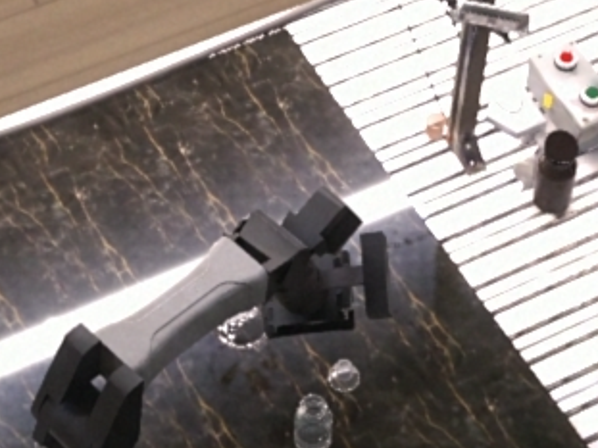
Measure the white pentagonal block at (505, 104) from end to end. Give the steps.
Physical size ≈ 8.0 cm
Opposite edges: (495, 88), (526, 136)
Size in the image = √((526 − 495)² + (136 − 88)²) = 57 px
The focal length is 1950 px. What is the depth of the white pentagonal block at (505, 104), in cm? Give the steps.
Distance from the camera = focal length × physical size ÷ size in the image = 1950 × 8.0 ÷ 57 = 273.7 cm
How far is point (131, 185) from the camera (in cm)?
253.0
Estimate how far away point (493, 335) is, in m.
2.404
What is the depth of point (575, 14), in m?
2.729
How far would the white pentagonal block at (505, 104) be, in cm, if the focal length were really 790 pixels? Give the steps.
Distance from the camera = focal length × physical size ÷ size in the image = 790 × 8.0 ÷ 57 = 110.9 cm
